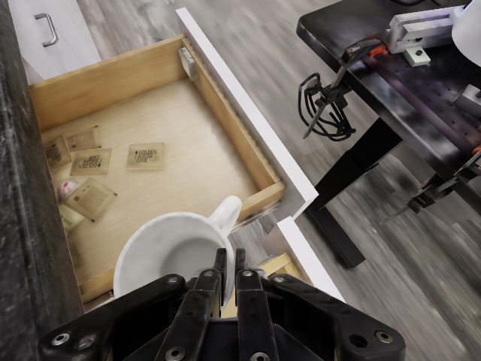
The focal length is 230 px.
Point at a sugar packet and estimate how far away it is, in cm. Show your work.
Position in the image: (95, 204)
Opposite edges: (79, 212), (102, 185)
Apparent size = sqrt((102 - 79)^2 + (212 - 185)^2) = 35 px
Actual size ≈ 5.3 cm
Distance from the camera = focal length * actual size / apparent size = 230 * 5.3 / 35 = 34.8 cm
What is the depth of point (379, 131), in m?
0.527
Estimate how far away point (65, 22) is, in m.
0.829
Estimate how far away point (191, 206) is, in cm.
36.5
